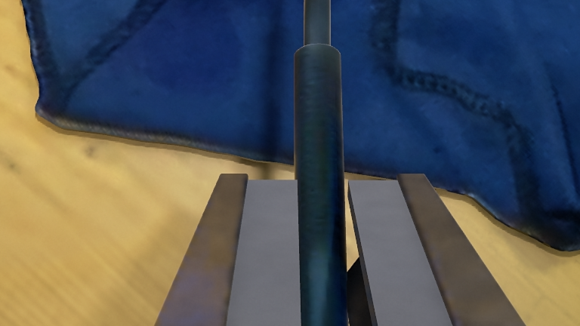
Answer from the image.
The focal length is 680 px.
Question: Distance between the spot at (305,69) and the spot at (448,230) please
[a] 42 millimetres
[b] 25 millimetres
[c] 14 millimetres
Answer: [a]

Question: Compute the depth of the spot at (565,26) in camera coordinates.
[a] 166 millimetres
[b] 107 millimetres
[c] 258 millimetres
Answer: [a]

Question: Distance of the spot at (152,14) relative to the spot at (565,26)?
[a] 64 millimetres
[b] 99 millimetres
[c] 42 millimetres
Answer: [b]

